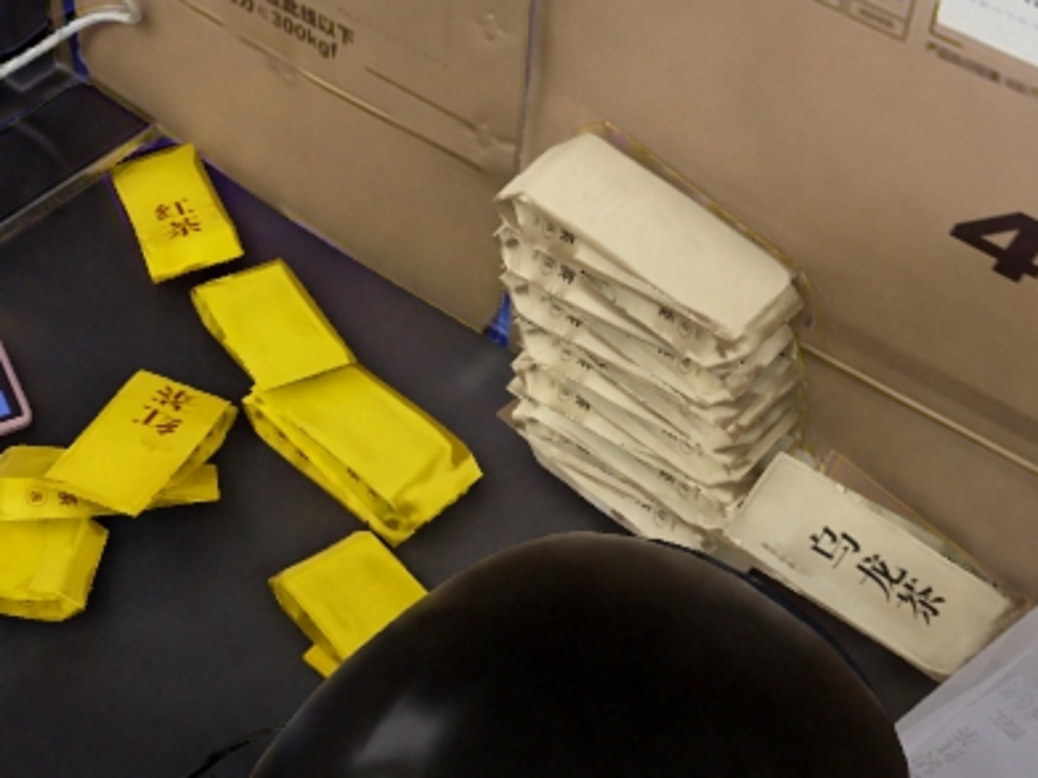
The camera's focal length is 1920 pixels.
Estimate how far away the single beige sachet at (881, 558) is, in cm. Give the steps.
Physical span ≈ 5.9 cm
Endpoints: (844, 620), (906, 520)
Span in the image = √((906 − 844)² + (620 − 520)²) = 118 px
Distance from the camera = focal length × physical span ÷ span in the image = 1920 × 5.9 ÷ 118 = 96.0 cm
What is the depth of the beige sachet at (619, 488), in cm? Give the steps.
Physical span ≈ 14.0 cm
Endpoints: (496, 412), (716, 549)
Span in the image = √((716 − 496)² + (549 − 412)²) = 259 px
Distance from the camera = focal length × physical span ÷ span in the image = 1920 × 14.0 ÷ 259 = 103.8 cm
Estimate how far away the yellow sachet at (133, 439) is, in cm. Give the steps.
Physical span ≈ 5.9 cm
Endpoints: (102, 411), (180, 481)
Span in the image = √((180 − 102)² + (481 − 411)²) = 105 px
Distance from the camera = focal length × physical span ÷ span in the image = 1920 × 5.9 ÷ 105 = 107.9 cm
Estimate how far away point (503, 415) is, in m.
1.037
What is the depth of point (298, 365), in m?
1.059
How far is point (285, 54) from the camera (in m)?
1.115
